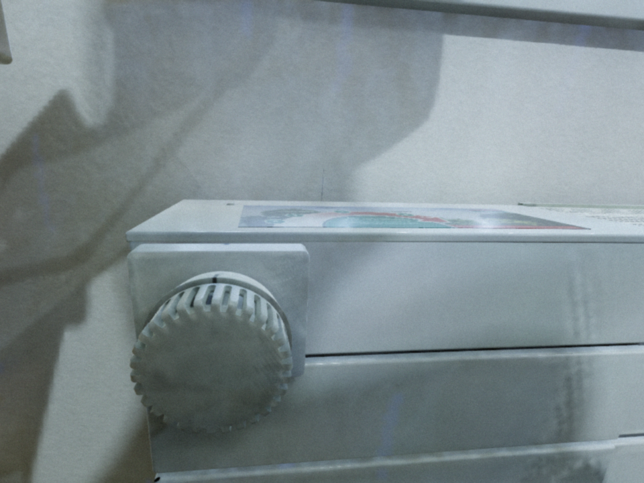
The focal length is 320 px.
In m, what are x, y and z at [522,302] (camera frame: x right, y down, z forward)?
(0.110, 0.034, 0.188)

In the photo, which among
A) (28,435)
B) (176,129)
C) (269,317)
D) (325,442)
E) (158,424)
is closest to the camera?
(269,317)

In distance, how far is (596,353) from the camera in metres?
0.209

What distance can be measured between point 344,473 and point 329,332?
98 millimetres

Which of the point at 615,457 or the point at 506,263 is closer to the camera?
the point at 506,263

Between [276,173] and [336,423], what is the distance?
18.5cm

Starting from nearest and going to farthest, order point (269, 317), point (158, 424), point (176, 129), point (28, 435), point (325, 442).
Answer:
point (269, 317), point (158, 424), point (325, 442), point (176, 129), point (28, 435)

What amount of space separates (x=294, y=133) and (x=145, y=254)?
0.168 meters

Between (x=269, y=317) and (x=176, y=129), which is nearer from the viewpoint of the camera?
(x=269, y=317)

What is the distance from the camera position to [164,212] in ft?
0.614

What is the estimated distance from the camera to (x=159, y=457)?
16.8cm

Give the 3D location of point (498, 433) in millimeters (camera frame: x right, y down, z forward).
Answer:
(109, 120, 211)

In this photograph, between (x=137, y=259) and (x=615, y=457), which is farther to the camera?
(x=615, y=457)

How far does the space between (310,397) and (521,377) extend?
12.7cm

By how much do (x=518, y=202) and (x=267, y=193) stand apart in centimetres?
23.4

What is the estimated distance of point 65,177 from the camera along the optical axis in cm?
22.5

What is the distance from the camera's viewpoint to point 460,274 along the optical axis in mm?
175

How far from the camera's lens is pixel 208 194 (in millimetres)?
251

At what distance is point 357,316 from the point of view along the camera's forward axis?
17.0 cm

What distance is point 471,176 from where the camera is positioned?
0.983ft

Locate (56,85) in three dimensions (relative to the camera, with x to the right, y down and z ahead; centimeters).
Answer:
(-19.2, -11.2, 20.9)

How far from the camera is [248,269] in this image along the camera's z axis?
13.8cm

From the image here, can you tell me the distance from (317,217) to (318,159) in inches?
3.67
